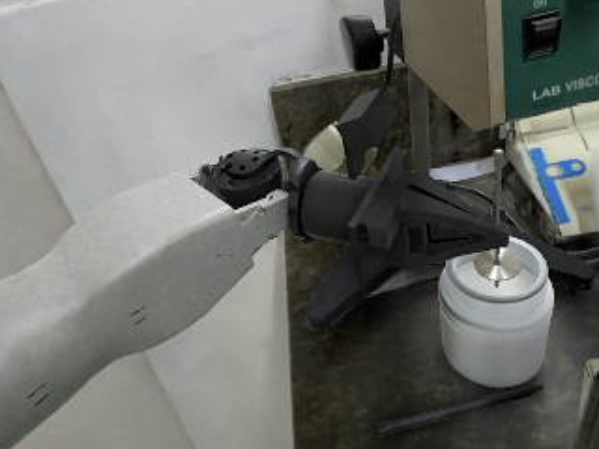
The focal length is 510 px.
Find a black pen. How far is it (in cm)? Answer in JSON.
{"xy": [422, 420], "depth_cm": 41.0}
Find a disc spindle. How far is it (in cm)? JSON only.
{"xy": [506, 264], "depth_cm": 38.4}
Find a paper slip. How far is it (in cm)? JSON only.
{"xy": [489, 163], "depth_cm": 69.2}
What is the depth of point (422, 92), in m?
0.446
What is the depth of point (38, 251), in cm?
78.8
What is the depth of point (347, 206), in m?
0.393
